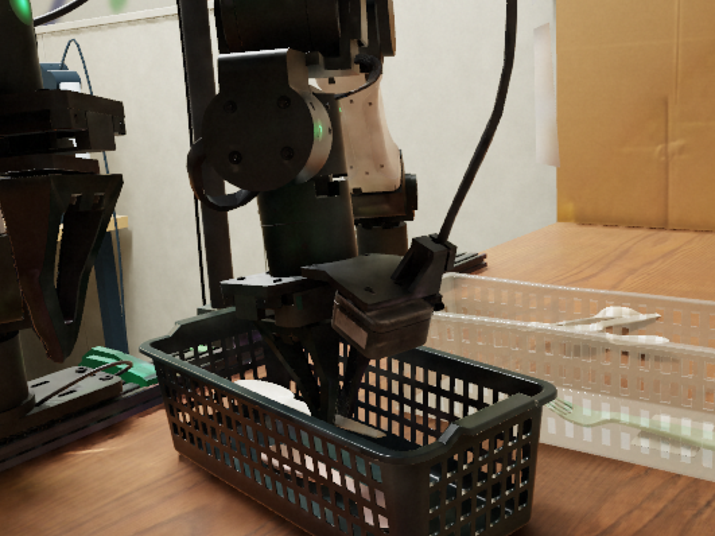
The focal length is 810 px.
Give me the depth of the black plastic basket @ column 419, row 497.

Approximately 0.399 m.

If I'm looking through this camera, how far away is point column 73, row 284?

Estimated at 0.340 m.

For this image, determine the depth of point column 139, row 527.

It's about 0.512 m away.

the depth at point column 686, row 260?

Somewhere near 1.110 m.

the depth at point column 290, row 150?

It's 0.401 m away.

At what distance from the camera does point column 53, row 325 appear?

I'd say 0.321 m.

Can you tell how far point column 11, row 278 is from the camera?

Around 0.570 m.

